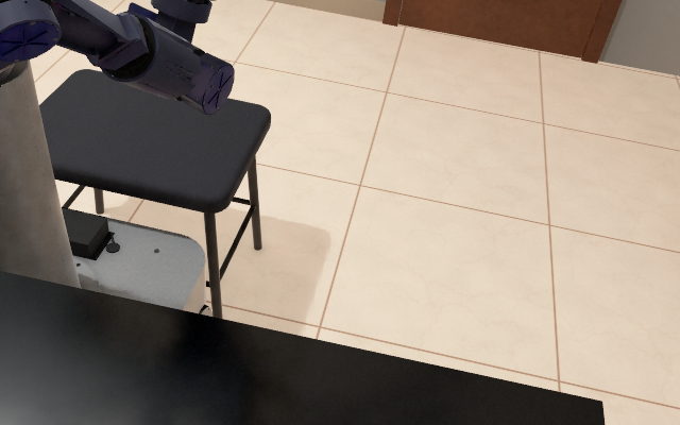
1. Report the depth value at the stool seen at (177,150).
a. 149 centimetres
b. 245 centimetres
a
2. How far from the camera would you say the surface at (10,206) is?
a. 292 centimetres
b. 175 centimetres
c. 63 centimetres
d. 105 centimetres
d
3. Which of these is closer to the viewer: the surface at (49,283) or the surface at (167,184)?
a. the surface at (49,283)
b. the surface at (167,184)
a
4. Compared with the surface at (116,237), is the surface at (95,374) farther from the camera?
a. No
b. Yes
a
5. the camera and the surface at (77,259) less than 60 centimetres apart?
a. Yes
b. No
b
6. How far would I have to move to get from the stool seen at (177,150) to the surface at (77,259) in a straight line?
a. 134 centimetres
b. 31 centimetres
c. 64 centimetres
b
